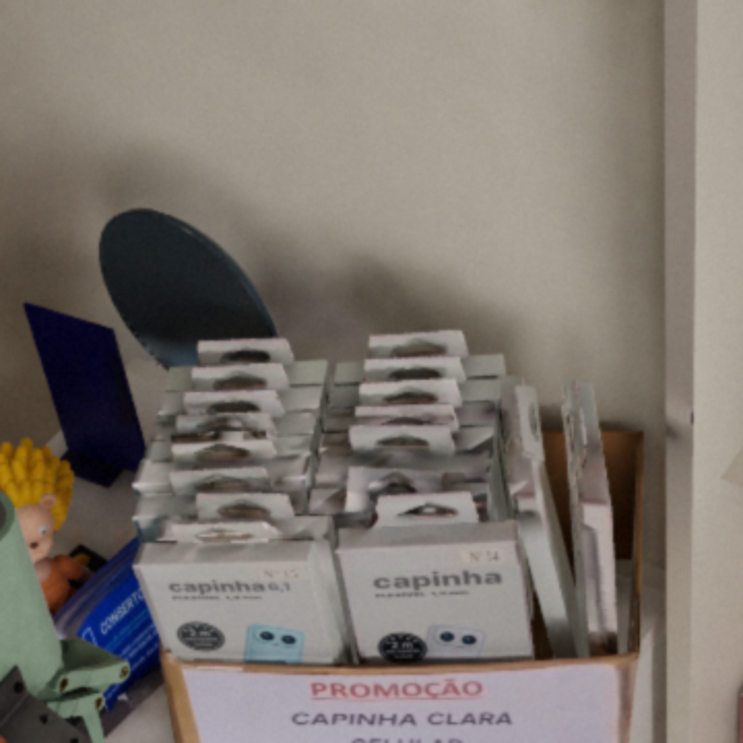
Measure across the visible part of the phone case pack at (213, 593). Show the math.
Actual size ≈ 8.9 cm
Opposite edges: (144, 595), (327, 590)
Apparent size = sqrt((327 - 144)^2 + (595 - 590)^2) = 183 px
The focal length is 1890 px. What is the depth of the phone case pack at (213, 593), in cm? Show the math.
Depth = focal length * actual size / apparent size = 1890 * 8.9 / 183 = 91.9 cm
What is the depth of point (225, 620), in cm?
92.7
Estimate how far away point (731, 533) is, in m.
1.013
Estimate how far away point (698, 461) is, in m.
0.933
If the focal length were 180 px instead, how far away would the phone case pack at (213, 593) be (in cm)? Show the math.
Depth = focal length * actual size / apparent size = 180 * 8.9 / 183 = 8.8 cm
